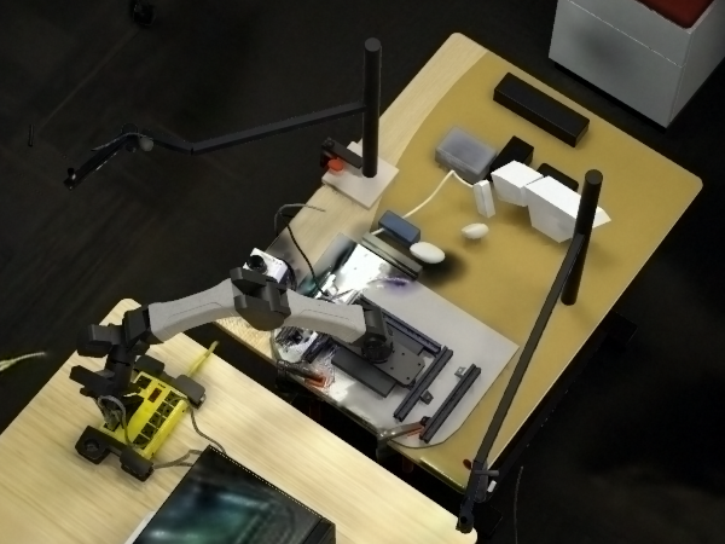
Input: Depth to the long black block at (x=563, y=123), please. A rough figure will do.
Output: The long black block at (x=563, y=123) sits about 470 centimeters away.
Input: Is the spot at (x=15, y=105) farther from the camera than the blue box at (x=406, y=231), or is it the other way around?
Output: That would be the spot at (x=15, y=105).
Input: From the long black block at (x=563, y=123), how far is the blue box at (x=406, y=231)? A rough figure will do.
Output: I get 44 centimeters.
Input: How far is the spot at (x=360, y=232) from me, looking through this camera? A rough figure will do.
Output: Its depth is about 461 centimeters.
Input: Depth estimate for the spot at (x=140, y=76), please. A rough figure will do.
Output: Around 580 centimeters.
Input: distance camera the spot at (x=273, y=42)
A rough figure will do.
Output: Its depth is about 586 centimeters.
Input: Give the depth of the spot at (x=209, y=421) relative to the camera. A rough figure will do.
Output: The camera is 438 centimeters from the spot at (x=209, y=421).
